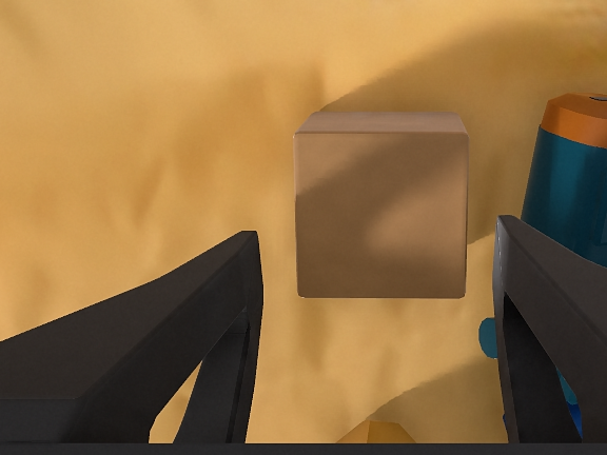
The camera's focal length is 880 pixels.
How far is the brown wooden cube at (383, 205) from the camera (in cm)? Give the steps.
Actual size ~ 3.0 cm
Edges: (295, 205), (467, 205)
Apparent size = 467 - 295 = 172 px
Distance = focal length * actual size / apparent size = 880 * 3.0 / 172 = 15.3 cm
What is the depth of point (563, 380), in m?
0.172
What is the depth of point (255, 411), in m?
0.194
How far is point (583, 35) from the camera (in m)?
0.175
